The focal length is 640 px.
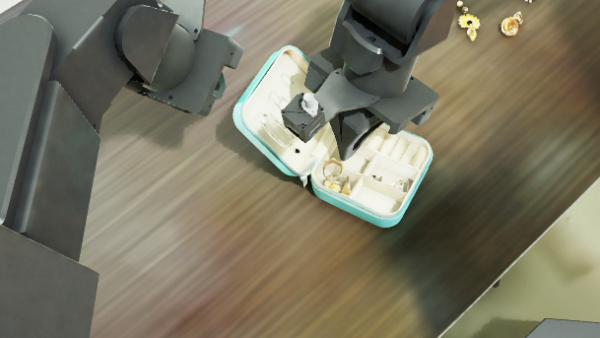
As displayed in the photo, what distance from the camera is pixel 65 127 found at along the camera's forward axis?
0.380 metres

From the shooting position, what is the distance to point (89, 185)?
1.323 ft

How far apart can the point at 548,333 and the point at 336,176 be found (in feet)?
2.027

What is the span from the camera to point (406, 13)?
46.7 cm

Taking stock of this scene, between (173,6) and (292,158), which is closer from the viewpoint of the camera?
(173,6)

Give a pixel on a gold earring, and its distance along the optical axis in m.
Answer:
(507,25), 0.725 m

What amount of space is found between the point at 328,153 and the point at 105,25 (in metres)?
0.286

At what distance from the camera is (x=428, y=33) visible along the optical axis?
0.481 m

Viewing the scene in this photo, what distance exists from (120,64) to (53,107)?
0.078m

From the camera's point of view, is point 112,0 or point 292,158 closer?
point 112,0

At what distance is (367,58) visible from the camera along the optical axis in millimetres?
503

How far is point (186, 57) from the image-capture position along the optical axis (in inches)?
19.63

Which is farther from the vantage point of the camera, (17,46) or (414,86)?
(414,86)

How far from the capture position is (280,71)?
2.029ft

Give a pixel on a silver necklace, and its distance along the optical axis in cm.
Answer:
(298, 150), 62.4 cm

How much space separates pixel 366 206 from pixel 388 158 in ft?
0.191

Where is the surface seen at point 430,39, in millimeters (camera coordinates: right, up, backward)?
(100, 99, -492)

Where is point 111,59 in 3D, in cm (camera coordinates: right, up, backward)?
(-12.5, 7.3, -42.7)

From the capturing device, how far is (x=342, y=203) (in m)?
0.610
